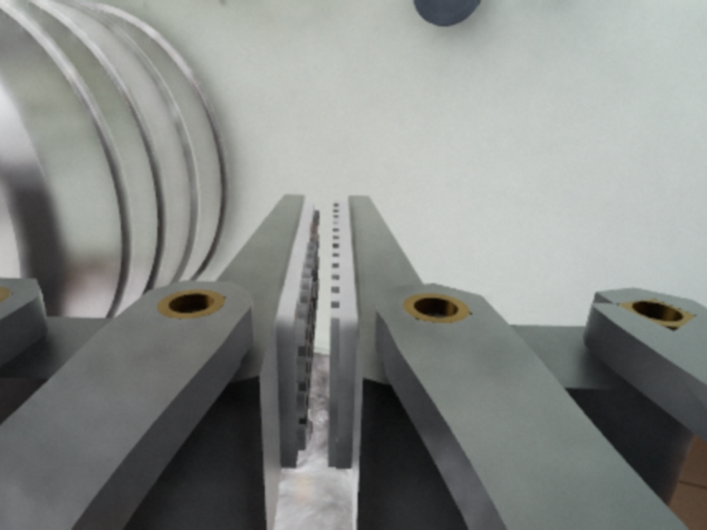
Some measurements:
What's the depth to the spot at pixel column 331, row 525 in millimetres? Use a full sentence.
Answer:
The z-distance from the camera to the spot at pixel column 331, row 525 is 382 mm.
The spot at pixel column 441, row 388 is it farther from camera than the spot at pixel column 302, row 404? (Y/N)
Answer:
N
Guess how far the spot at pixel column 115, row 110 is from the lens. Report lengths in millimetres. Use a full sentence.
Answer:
The spot at pixel column 115, row 110 has a depth from the camera of 175 mm.
